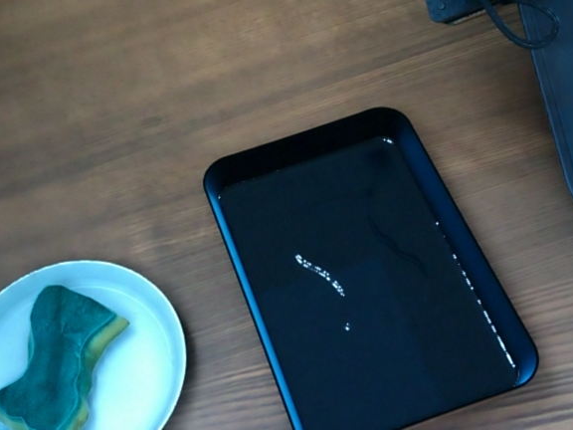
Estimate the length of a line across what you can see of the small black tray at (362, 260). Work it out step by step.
True span ≈ 26.6 cm
Opposite edges: (317, 126), (427, 423)
Span in the image = √((427 − 317)² + (423 − 126)²) = 317 px
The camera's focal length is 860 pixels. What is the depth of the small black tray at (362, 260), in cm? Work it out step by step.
Distance from the camera = focal length × true span ÷ span in the image = 860 × 26.6 ÷ 317 = 72.2 cm
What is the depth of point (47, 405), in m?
0.64
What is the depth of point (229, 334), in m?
0.70
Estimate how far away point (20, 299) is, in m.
0.72
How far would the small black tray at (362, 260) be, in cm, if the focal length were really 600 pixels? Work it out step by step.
Distance from the camera = focal length × true span ÷ span in the image = 600 × 26.6 ÷ 317 = 50.3 cm
